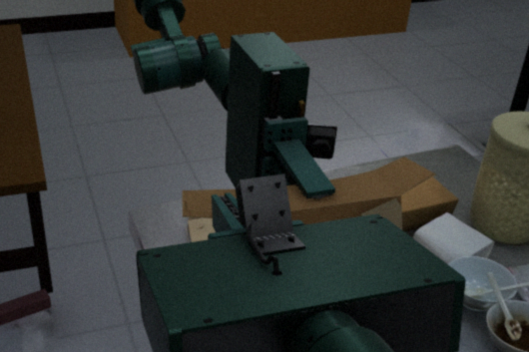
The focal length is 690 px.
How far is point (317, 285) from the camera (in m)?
0.34
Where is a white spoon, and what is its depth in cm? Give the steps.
Position in the image: (509, 322)
Edge pixels: (487, 275), (518, 338)
Apparent size = sqrt((518 - 487)**2 + (338 - 275)**2) = 70 px
Actual size ~ 9.4 cm
Depth = focal length * actual size / apparent size = 690 * 9.4 / 70 = 92.7 cm
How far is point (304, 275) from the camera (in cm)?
34.9
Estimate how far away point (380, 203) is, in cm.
55.4
